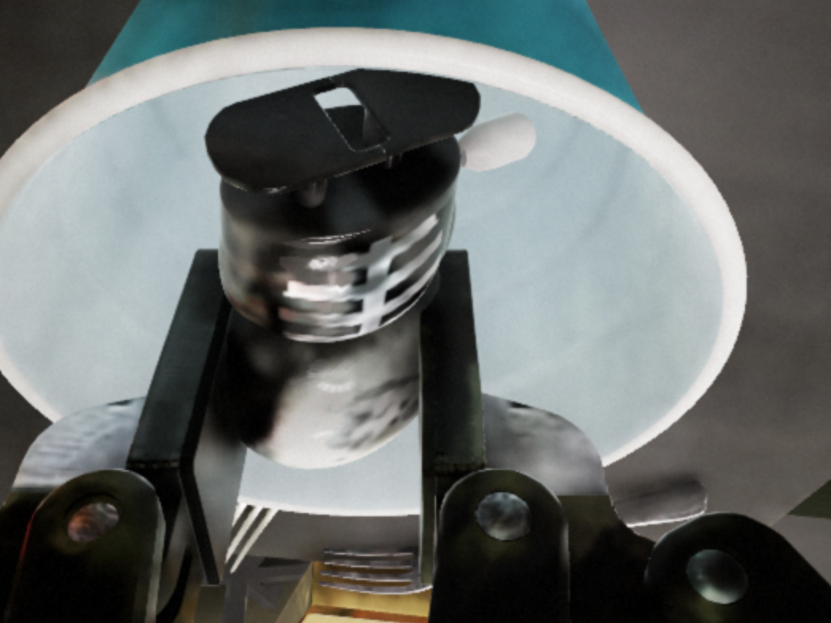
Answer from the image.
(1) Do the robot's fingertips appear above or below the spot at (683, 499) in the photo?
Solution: In the photo, the robot's fingertips are above the spot at (683, 499).
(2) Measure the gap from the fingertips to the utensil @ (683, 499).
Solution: 308 mm in a straight line.
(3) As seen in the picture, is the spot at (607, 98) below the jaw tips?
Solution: No.
